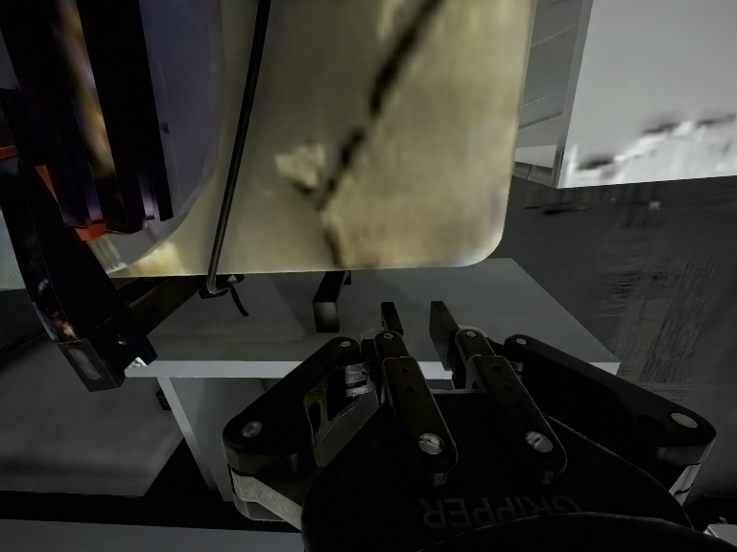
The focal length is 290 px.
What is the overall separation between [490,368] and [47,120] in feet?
0.53

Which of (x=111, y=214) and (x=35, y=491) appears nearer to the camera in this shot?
(x=111, y=214)

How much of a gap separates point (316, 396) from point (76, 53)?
0.12m

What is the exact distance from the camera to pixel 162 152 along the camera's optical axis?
11.8 cm

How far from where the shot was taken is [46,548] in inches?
10.05

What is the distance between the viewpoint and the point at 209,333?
0.21 meters

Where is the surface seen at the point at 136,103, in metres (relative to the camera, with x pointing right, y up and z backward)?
(-0.082, 0.062, -0.103)

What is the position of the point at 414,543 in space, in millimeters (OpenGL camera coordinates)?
(9, -51, -55)

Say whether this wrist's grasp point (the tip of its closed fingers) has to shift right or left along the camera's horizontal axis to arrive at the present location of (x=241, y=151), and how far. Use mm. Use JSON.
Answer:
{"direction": "left", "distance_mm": 76}

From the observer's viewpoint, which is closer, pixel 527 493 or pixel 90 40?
pixel 527 493

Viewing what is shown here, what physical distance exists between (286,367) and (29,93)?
0.15 metres

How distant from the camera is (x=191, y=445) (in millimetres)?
258

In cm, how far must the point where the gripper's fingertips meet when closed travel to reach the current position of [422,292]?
8.3

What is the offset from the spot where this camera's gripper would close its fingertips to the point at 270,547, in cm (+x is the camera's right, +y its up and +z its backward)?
(-10.3, -19.2, -6.1)

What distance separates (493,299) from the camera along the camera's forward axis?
23.3cm

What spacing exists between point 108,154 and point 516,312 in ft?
0.78

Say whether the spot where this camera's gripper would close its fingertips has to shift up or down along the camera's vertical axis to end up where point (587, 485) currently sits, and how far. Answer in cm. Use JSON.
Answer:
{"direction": "down", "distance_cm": 2.3}

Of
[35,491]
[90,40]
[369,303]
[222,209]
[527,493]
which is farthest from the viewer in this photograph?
[35,491]

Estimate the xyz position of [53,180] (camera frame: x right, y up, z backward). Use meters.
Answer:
(-0.109, 0.033, -0.101)

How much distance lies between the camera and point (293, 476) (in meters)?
0.07

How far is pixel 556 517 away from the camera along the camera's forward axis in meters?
0.04

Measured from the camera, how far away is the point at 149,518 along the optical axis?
23.2cm

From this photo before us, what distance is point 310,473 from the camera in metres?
0.07

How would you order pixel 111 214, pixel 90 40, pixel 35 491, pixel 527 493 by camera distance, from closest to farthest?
pixel 527 493 → pixel 90 40 → pixel 111 214 → pixel 35 491

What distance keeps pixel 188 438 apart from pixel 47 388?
280 mm

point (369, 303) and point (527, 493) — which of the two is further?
point (369, 303)
